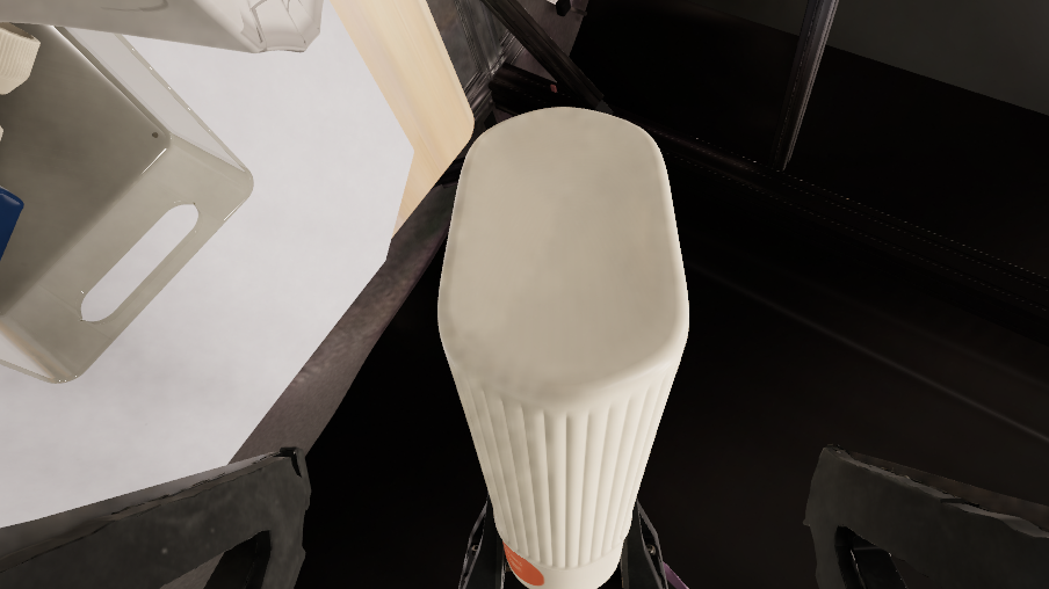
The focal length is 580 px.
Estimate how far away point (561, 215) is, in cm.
14.0
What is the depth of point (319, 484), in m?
1.54
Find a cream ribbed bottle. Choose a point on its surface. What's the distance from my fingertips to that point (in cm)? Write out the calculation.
Where the fingertips would meet: pixel (555, 482), depth: about 9.6 cm
Cream ribbed bottle: pixel (566, 373), depth: about 11.4 cm
Forward = object depth - fingertip depth = 11.4 - 9.6 = 1.8 cm
Right of the fingertips: about 0.2 cm
Down from the fingertips: about -1.8 cm
Total distance = sqrt(forward^2 + right^2 + down^2) = sqrt(1.8^2 + 0.2^2 + (-1.8)^2) = 2.6 cm
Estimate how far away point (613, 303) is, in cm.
12.5
